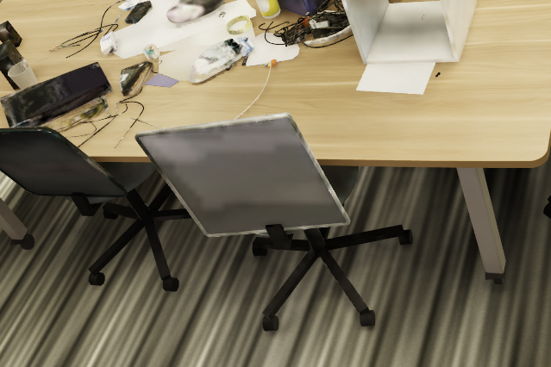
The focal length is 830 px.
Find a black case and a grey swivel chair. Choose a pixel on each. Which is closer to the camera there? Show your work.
Black case: pixel (22, 110), depth ≈ 299.4 cm
Grey swivel chair: pixel (266, 171), depth ≈ 236.0 cm
Compare the depths: 236.0 < 299.4
Closer: grey swivel chair
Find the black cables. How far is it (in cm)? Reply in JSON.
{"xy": [337, 31], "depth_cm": 281.5}
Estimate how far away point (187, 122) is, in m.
2.732
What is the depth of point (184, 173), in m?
2.409
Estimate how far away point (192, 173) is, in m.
2.404
